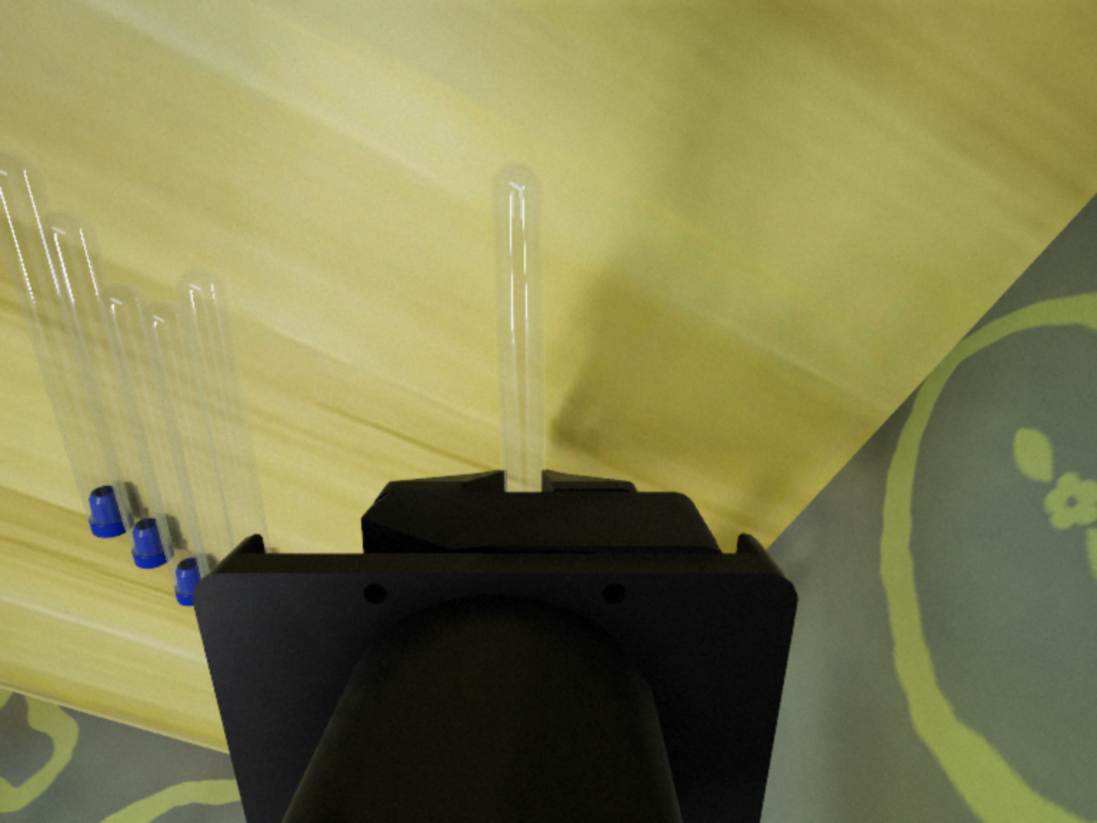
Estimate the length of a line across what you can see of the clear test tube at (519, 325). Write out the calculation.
True span ≈ 1.5 cm
Endpoints: (495, 326), (545, 325)
Span in the image = √((545 - 495)² + (326 - 325)²) = 50 px
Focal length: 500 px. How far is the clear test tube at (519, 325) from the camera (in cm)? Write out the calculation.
Depth = focal length · true span / span in the image = 500 · 1.5 / 50 = 15.0 cm
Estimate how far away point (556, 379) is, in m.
0.207
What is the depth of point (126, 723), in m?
0.334
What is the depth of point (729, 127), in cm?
16.3
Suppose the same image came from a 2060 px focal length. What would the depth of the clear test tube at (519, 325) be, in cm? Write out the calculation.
Depth = focal length · true span / span in the image = 2060 · 1.5 / 50 = 61.8 cm
